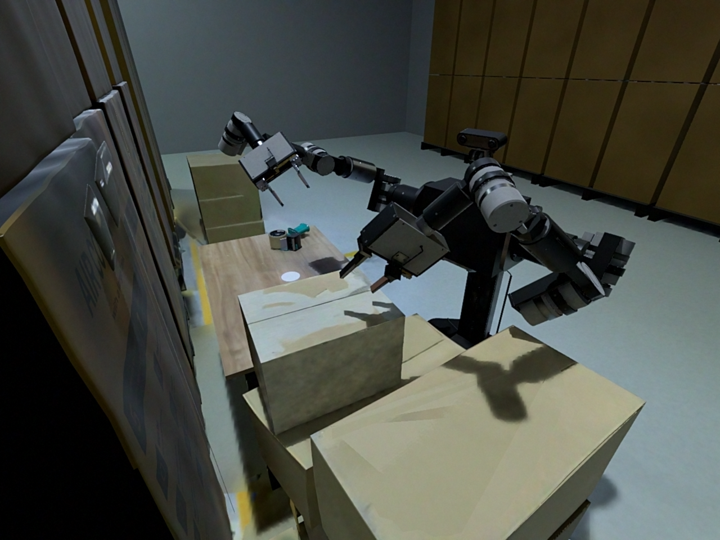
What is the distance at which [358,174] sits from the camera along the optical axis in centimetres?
139.0

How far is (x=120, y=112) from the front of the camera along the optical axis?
1.592 meters

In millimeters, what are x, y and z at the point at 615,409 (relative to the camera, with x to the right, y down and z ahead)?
(429, 235, 592)

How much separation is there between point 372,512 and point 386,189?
4.140ft

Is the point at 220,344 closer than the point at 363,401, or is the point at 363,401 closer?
the point at 363,401

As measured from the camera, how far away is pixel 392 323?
69.2 centimetres

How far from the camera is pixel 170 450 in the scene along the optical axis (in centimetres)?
62.3

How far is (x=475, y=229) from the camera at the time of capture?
3.915 ft

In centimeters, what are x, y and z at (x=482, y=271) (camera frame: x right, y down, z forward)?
(42.7, 0.7, 123.0)

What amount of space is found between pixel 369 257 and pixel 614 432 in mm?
482

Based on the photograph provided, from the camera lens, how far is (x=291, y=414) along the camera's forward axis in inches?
26.82

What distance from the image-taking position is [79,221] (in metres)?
0.444

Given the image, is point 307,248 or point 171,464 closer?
point 171,464

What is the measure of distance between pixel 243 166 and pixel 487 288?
1.152 metres

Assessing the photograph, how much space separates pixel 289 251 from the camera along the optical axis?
1.679 metres

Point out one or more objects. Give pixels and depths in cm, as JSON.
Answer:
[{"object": "tan cardboard box", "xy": [315, 342], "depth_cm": 63.3}, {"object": "teal tape dispenser", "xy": [288, 243], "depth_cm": 167.0}]

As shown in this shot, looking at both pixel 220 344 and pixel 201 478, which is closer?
pixel 201 478

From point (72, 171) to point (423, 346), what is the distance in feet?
2.518
